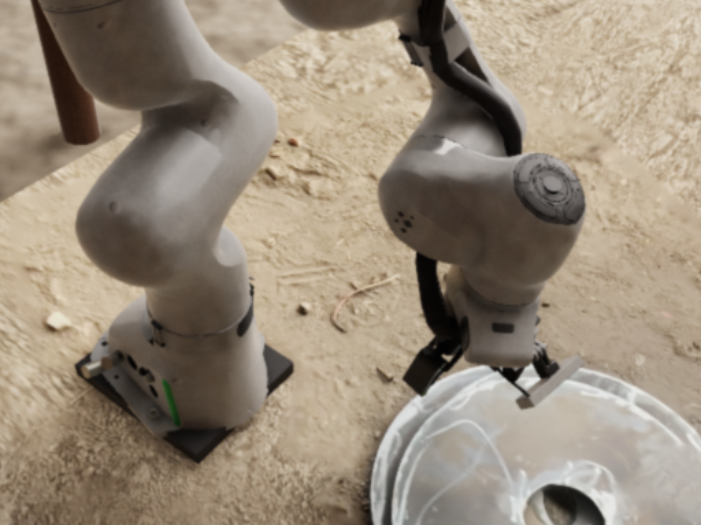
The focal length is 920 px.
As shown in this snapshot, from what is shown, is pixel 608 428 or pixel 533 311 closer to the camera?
pixel 533 311

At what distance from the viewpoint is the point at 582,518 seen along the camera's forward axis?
100.5cm

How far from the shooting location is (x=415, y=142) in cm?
82.1

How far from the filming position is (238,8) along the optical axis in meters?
1.82

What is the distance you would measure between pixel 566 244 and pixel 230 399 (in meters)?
0.45

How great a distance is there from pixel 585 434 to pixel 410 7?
0.56 m

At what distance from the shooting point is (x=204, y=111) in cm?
83.2

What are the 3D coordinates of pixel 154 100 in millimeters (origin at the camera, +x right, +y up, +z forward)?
(-165, 137, 774)

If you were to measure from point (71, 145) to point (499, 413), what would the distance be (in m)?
0.82

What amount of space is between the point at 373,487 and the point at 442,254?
0.33 metres

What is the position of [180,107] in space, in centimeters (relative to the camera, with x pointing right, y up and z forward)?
(-15.4, 14.0, 83.0)

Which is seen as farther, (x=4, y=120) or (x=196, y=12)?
(x=196, y=12)

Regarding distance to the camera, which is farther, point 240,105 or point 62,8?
point 240,105

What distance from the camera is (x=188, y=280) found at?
84.7 cm

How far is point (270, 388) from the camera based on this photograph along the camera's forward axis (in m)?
1.11

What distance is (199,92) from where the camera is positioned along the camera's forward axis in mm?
807

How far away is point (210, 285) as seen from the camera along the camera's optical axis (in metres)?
0.89
